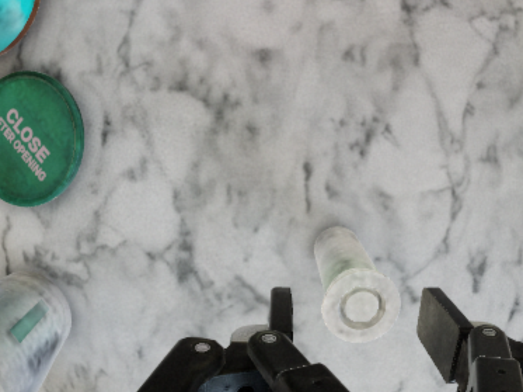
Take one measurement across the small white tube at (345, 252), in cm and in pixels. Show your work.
True size ≈ 2.6 cm
Edges: (317, 265), (361, 245)
Size in pixels = √((361 − 317)² + (265 − 245)²) = 48 px
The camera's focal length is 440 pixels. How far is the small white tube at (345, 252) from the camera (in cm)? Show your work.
Depth = focal length × true size ÷ size in pixels = 440 × 2.6 ÷ 48 = 23.8 cm
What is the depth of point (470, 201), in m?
0.266
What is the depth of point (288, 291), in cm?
15.8
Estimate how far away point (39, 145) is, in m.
0.245
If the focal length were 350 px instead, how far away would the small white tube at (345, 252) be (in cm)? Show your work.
Depth = focal length × true size ÷ size in pixels = 350 × 2.6 ÷ 48 = 19.0 cm
